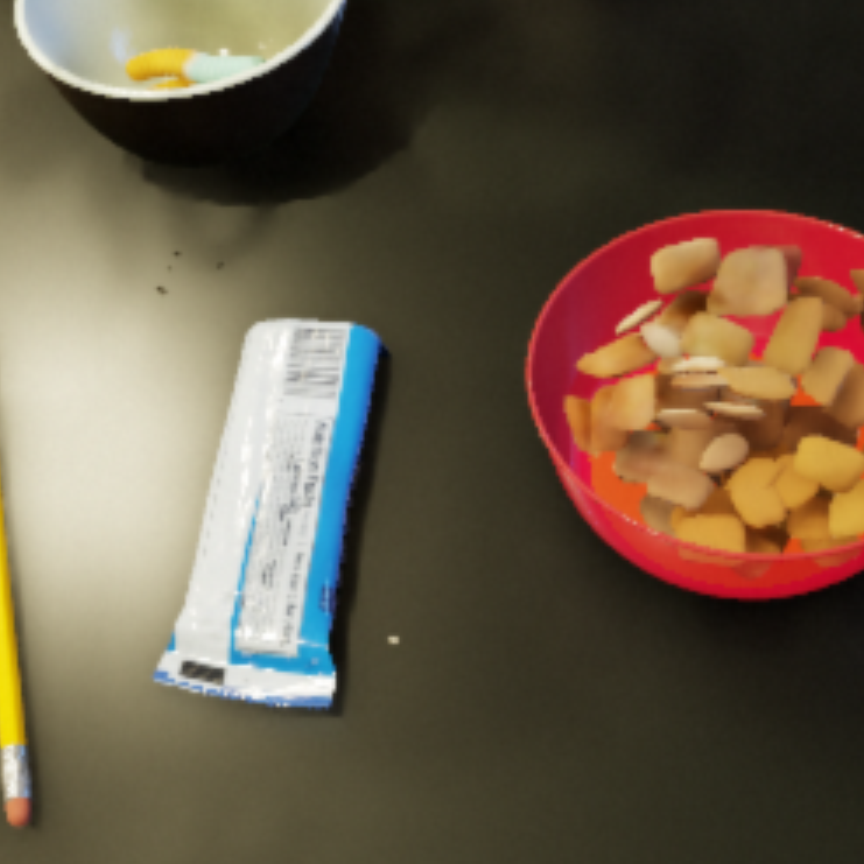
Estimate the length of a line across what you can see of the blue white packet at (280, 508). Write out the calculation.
Real size ≈ 4.2 cm
Edges: (210, 496), (349, 521)
Size in the image = sqrt((349 - 210)^2 + (521 - 496)^2) = 141 px
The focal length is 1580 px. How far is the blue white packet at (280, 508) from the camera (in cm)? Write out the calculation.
Distance = focal length * real size / size in the image = 1580 * 4.2 / 141 = 47.1 cm
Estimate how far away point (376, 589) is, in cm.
45.5
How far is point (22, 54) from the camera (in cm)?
62.2
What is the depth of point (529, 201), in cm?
53.9
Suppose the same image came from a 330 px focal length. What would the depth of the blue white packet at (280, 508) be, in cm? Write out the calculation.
Distance = focal length * real size / size in the image = 330 * 4.2 / 141 = 9.8 cm
